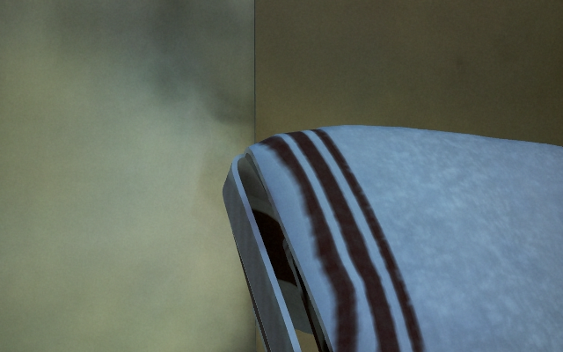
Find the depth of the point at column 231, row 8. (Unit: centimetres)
73.7
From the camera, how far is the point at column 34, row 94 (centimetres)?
62.4
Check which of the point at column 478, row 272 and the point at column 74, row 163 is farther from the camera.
point at column 74, row 163
